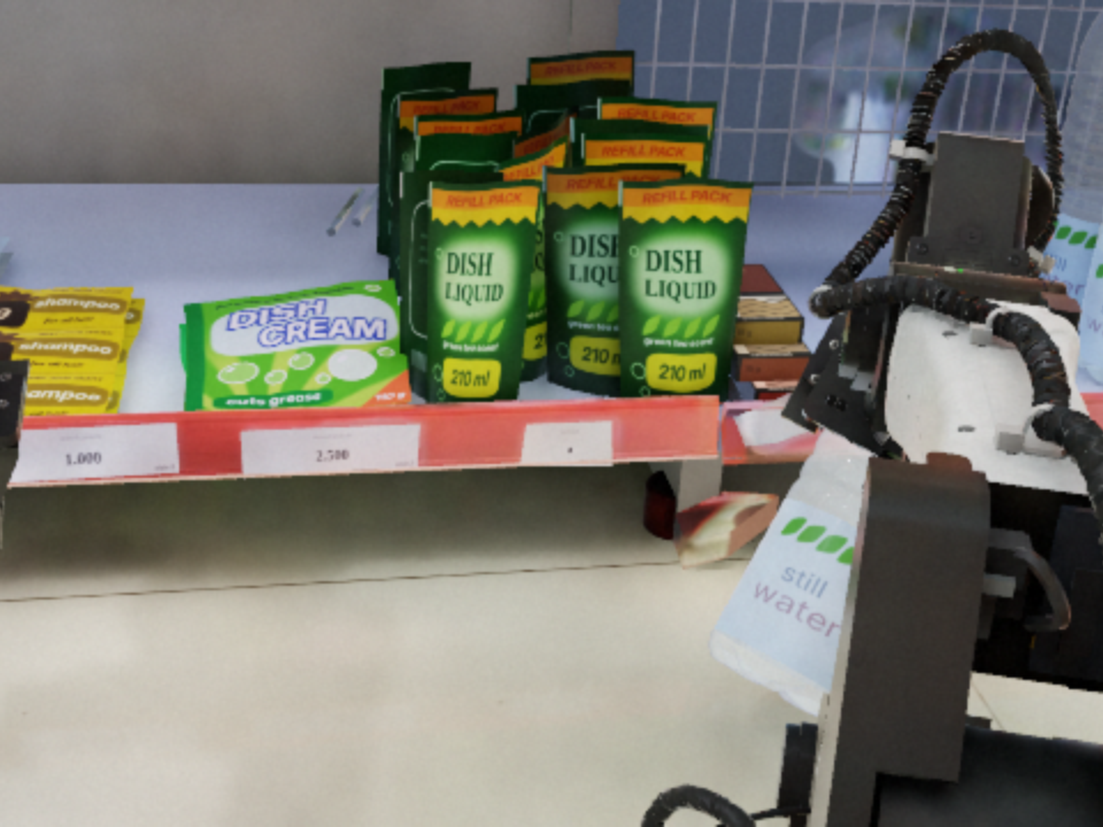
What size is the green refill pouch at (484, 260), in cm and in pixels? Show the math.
Real size ≈ 13.5 cm
Endpoints: (483, 401), (486, 184)
Apparent size = √((486 - 483)² + (401 - 184)²) = 217 px
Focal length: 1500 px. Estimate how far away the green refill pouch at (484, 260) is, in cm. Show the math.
Depth = focal length · real size / apparent size = 1500 · 13.5 / 217 = 93.3 cm
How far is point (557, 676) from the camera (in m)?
0.879
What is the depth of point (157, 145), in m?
1.254
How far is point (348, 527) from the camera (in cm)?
100.6
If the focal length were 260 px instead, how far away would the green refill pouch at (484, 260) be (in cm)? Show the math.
Depth = focal length · real size / apparent size = 260 · 13.5 / 217 = 16.2 cm
